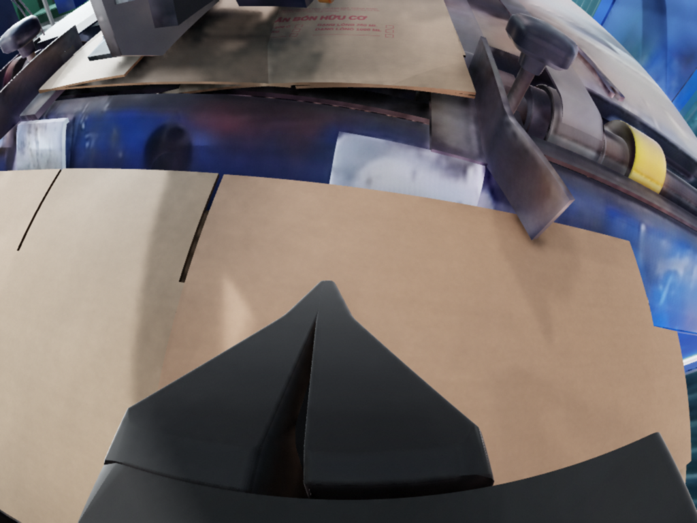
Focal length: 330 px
Checking: how far is the surface at column 649, row 189 from my camera right now? Roughly is fine. Answer in a sentence. -> The surface at column 649, row 189 sits about 0.27 m away.
Report the point-to-point distance between the surface at column 604, row 151 and the surface at column 195, row 225. Roughly is fine. Tell me briefly. -> Around 0.47 m.
I'd like to know which is nearer the camera: the surface at column 92, row 433 or the surface at column 398, row 504. Answer in a sentence. -> That's the surface at column 398, row 504.
Which is the more faraway one, the surface at column 490, row 314 or the surface at column 302, row 374? Tell me briefly. -> Farther: the surface at column 490, row 314
